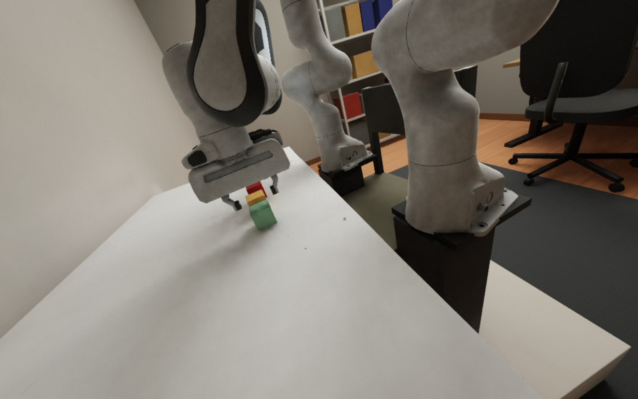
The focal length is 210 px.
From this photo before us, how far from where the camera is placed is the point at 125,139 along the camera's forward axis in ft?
3.40

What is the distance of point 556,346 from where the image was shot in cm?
59.5

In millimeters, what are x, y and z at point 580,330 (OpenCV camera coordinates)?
(770, 386, 608)

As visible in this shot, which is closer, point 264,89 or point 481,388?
point 481,388

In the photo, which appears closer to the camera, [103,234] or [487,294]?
[103,234]

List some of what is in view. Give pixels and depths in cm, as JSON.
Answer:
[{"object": "green block", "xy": [260, 214], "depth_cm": 46.3}]

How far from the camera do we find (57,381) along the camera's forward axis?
290 millimetres

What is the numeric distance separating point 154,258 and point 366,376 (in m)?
0.55

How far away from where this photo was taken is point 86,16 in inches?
44.77

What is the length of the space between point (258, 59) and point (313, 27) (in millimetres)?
498

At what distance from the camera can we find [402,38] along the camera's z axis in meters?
0.30

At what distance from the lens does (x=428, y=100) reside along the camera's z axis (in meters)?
0.33

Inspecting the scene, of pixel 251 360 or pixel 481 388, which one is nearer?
pixel 481 388

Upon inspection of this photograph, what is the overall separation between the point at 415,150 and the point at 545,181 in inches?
70.77

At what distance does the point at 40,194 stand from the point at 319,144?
840 mm

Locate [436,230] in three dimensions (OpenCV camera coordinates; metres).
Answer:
(0.228, 0.060, 0.403)

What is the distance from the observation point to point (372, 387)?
191 mm

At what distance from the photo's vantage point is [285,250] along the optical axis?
0.40 m
